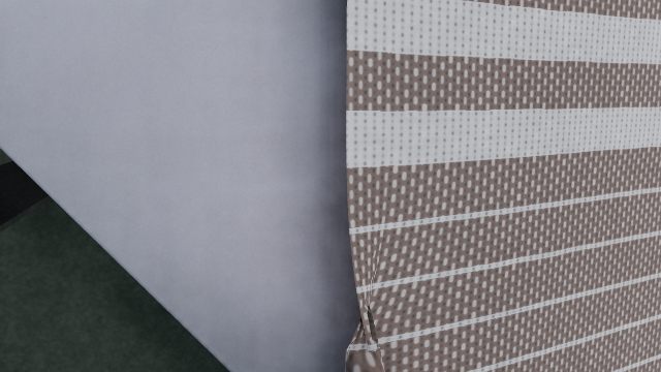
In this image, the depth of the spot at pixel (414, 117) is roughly 101 mm.
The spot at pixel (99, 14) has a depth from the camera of 99 mm.
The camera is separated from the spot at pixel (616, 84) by 125 mm.
